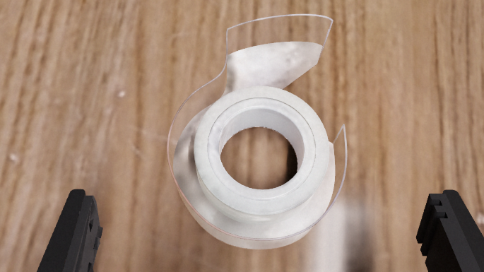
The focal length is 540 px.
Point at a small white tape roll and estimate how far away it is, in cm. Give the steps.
Pixel: (264, 52)
Endpoints: (242, 22), (268, 249)
Size in the image = sqrt((268 - 242)**2 + (249 - 22)**2) = 228 px
Real size ~ 8.1 cm
Distance = focal length * real size / size in the image = 540 * 8.1 / 228 = 19.2 cm
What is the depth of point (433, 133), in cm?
20.0
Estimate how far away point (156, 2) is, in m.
0.223
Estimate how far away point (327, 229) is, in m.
0.186
